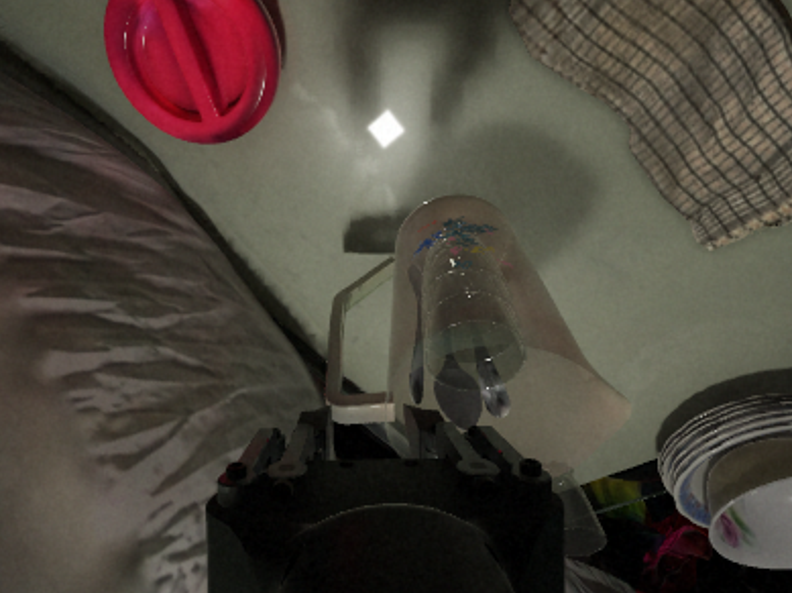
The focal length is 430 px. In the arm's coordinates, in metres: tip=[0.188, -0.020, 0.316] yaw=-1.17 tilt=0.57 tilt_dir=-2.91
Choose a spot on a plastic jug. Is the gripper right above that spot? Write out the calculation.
Plastic jug: pixel (448, 276)
Spot straight below the gripper: (383, 206)
Gap right in the picture ≈ 0.050 m
Gap up in the picture ≈ 0.019 m (measured parallel to the ground, though from here the point appears below the landing spot)
Picture right, in the arm's axes = (cos(yaw), sin(yaw)) = (cos(-1.17), sin(-1.17)) = (0.390, -0.921)
Picture up, in the arm's axes = (-sin(yaw), cos(yaw)) = (0.921, 0.390)
Move = gap right × picture right + gap up × picture up = 0.050 × (0.390, -0.921) + 0.019 × (0.921, 0.390) = (0.037, -0.039) m
Goal = tip + move = (0.188, -0.020) + (0.037, -0.039) = (0.225, -0.059) m
Distance to move = √(0.037² + (-0.039)²) = 0.054 m
Lined up (within 0.02 m)? 0.054 ≥ 0.02, so no
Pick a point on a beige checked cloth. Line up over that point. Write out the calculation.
Beige checked cloth: pixel (715, 92)
Spot straight below the gripper: (383, 206)
Gap right in the picture ≈ 0.269 m
Gap up in the picture ≈ 0.112 m
Picture right, in the arm's axes = (cos(yaw), sin(yaw)) = (cos(-1.17), sin(-1.17)) = (0.390, -0.921)
Picture up, in the arm's axes = (-sin(yaw), cos(yaw)) = (0.921, 0.390)
Move = gap right × picture right + gap up × picture up = 0.269 × (0.390, -0.921) + 0.112 × (0.921, 0.390) = (0.208, -0.204) m
Goal = tip + move = (0.188, -0.020) + (0.208, -0.204) = (0.396, -0.224) m
Distance to move = √(0.208² + (-0.204)²) = 0.291 m
Lined up before the move (within 0.02 m)? 0.291 ≥ 0.02, so no
